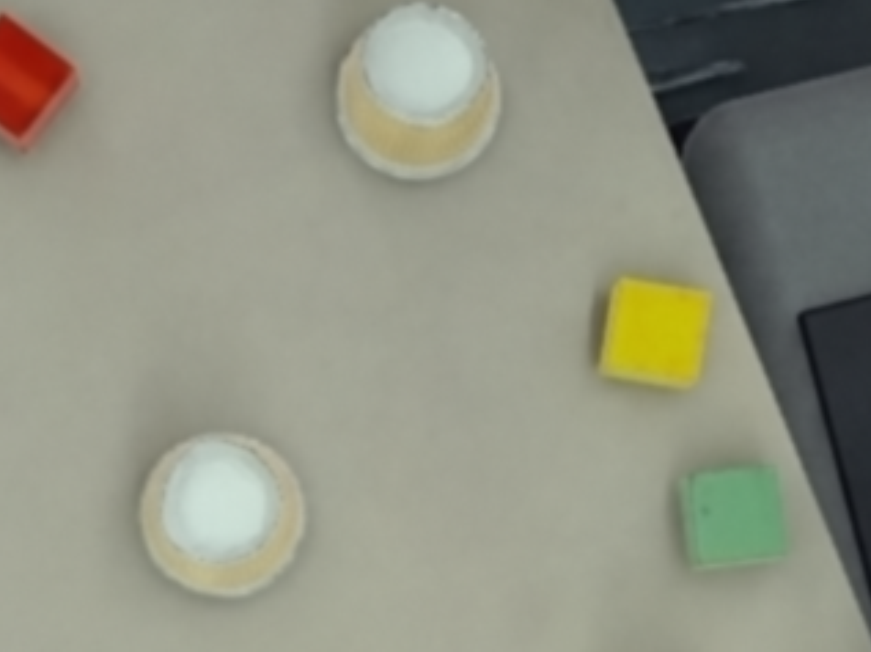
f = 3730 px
Question: Please check if the green block at pixel (743, 504)'s width goes beyond 0.06 m.
[A] No
[B] Yes
Answer: A

Question: Does the yellow block at pixel (647, 337) measure wider than 0.07 m across?
[A] No
[B] Yes
Answer: A

